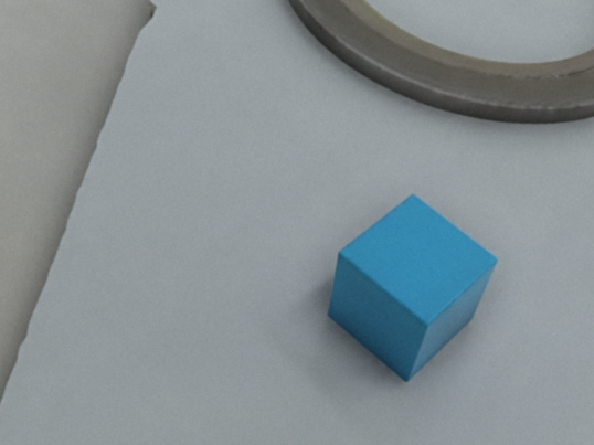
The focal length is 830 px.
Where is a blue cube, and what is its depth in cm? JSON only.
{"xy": [411, 308], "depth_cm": 13.4}
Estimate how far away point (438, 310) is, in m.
0.135
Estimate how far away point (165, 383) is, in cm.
14.1
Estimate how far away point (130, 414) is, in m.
0.136
